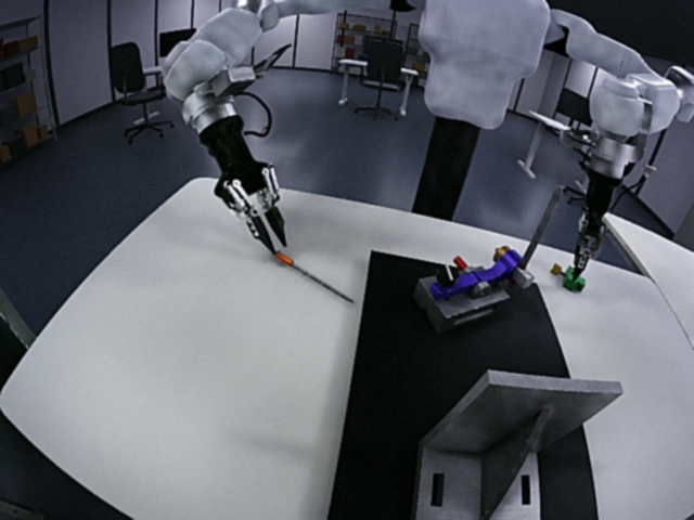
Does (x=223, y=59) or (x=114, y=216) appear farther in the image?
(x=114, y=216)

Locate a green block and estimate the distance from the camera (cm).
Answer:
[568, 276], 47.0 cm

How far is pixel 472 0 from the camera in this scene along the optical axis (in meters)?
0.47

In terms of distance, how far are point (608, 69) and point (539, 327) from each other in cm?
65.1

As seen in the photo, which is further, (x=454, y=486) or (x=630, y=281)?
(x=630, y=281)

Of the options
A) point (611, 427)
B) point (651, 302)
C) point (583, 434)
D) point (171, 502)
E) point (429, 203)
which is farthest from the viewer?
point (429, 203)

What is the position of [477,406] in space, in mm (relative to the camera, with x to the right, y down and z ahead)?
(83, 93, 171)

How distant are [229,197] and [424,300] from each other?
28.2cm

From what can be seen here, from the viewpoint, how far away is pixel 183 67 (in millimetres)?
320

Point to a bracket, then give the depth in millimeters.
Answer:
[498, 443], 203 millimeters

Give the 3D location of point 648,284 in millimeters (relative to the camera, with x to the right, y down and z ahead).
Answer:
(786, 63, 539)

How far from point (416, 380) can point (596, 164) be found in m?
0.42

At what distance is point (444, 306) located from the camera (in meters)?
0.34

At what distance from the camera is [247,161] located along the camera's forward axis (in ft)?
1.30

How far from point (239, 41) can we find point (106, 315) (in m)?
0.46

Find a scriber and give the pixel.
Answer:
(282,258)

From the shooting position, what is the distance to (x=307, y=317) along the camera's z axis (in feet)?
1.22

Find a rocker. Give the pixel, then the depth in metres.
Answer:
[499, 273], 0.366 metres

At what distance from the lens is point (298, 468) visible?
0.766ft

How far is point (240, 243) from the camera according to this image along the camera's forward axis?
46.4 cm

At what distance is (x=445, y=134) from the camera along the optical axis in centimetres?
72.8

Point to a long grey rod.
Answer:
(543,226)
